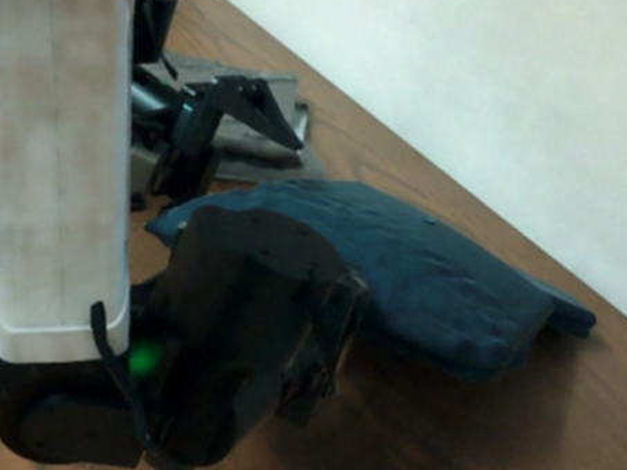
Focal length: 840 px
Q1. is point (580, 241) nearer to camera compared to point (442, 111)
[1] No
[2] Yes
A1. 2

Q2. What is the direct line distance between point (521, 427) and point (456, 147)?
[1] 20.3 cm
[2] 44.2 cm
[3] 210.1 cm
[4] 96.4 cm
A2. 2

Q3. At what distance from the camera does point (25, 18) appear?
[1] 28.3 cm
[2] 9.3 cm
[3] 49.6 cm
[4] 16.2 cm
A3. 1

Q4. is point (597, 250) nearer to camera compared to point (456, 147)
[1] Yes
[2] No
A4. 1

Q5. What's the distance to point (521, 427) from the camera position?
[1] 117.7 cm
[2] 36.9 cm
[3] 65.9 cm
A5. 3

Q6. What depth does the camera see point (327, 65) at?
[1] 544.9 cm
[2] 57.6 cm
[3] 257.7 cm
[4] 121.9 cm
A6. 4

Q7. What's the straight distance from point (580, 241) over to point (327, 65)?
[1] 34.2 cm
[2] 50.1 cm
A7. 2

